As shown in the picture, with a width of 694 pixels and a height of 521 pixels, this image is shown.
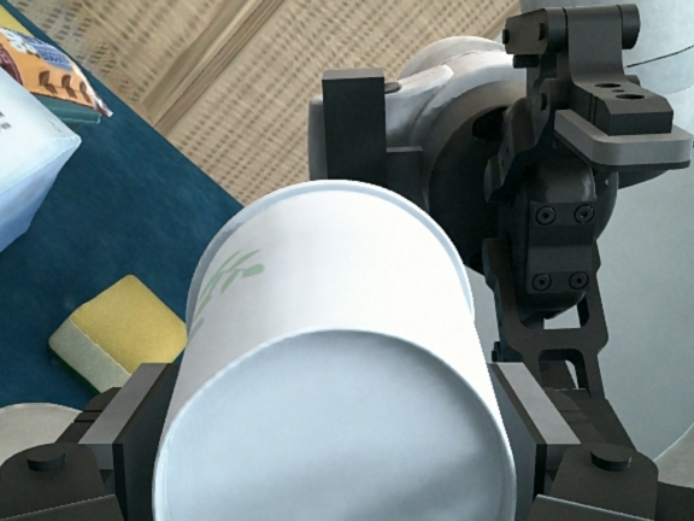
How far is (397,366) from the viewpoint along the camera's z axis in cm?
10.4

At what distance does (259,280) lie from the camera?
0.12m

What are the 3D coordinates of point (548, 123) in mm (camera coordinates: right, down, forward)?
(56, -38, 200)

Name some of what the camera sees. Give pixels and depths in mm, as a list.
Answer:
- food package [43,77]: 585 mm

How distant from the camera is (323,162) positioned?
329 mm

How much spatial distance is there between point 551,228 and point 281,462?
149 mm

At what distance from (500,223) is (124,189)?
0.56m

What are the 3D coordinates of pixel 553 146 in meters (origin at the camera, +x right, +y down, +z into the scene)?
(0.061, -0.034, 0.215)

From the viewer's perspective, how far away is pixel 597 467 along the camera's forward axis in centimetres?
9.6

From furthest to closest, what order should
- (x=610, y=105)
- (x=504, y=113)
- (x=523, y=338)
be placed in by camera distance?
(x=504, y=113), (x=523, y=338), (x=610, y=105)

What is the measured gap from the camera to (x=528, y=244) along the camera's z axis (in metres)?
0.24

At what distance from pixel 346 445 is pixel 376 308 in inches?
0.82

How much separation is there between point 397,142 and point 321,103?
39mm

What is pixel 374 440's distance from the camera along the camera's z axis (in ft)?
0.35

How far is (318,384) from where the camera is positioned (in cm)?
10.4

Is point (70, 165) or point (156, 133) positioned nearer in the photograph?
point (70, 165)

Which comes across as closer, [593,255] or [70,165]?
[593,255]

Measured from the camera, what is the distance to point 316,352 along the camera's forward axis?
10.3 centimetres
